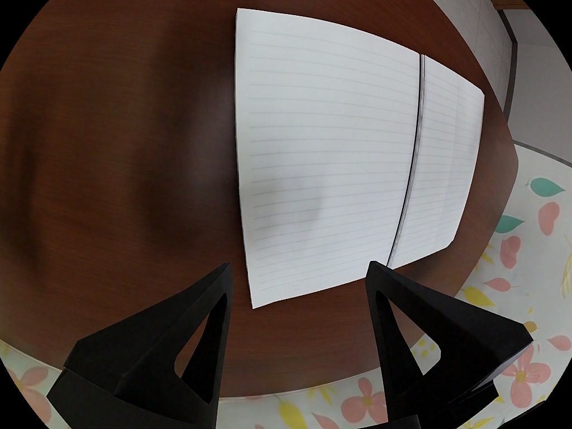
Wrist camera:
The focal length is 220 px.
**Question:** Compute the depth of the white lined notebook at (323, 176) in camera coordinates. I need it in cm. Round it. Number only.
**Answer:** 14

**Question:** I want to know how far the point at (280, 253) is from the camera. I need it in cm. Round it. Number only.
**Answer:** 16

**Question:** nearer the camera? the point at (244, 43) or the point at (89, 323)
**Answer:** point at (244, 43)

**Question:** Which is farther out, the point at (74, 266) or the point at (400, 240)?
**Answer:** point at (400, 240)

**Question:** For this image, is the camera closer to the point at (357, 10) or not, when compared with the point at (477, 136)? Yes or no?
**Answer:** yes

**Question:** Any idea how far the white lined notebook at (323, 176) is from the point at (89, 323) in cm? Round it. Number only.
**Answer:** 26

